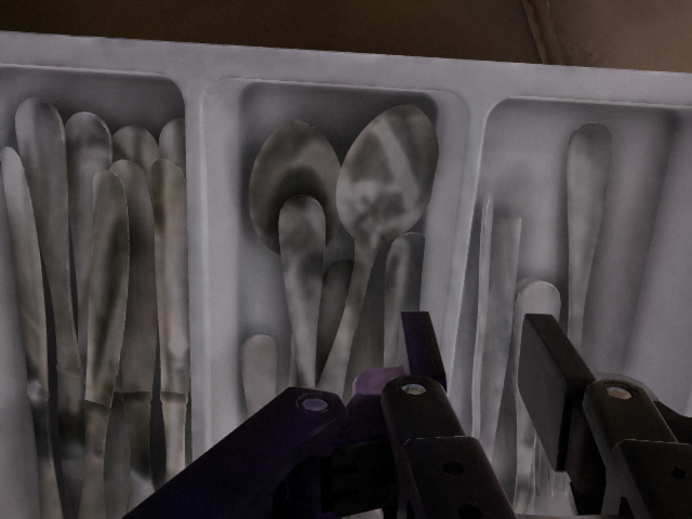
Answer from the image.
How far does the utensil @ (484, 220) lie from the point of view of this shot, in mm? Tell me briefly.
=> It's about 247 mm away.
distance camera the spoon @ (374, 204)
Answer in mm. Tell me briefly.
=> 263 mm, roughly.
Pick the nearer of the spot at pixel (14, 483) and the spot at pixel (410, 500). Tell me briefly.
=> The spot at pixel (410, 500), I think.
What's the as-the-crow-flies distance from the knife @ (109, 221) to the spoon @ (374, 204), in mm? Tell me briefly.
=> Best guess: 104 mm.
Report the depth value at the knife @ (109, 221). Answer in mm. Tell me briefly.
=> Close to 254 mm.
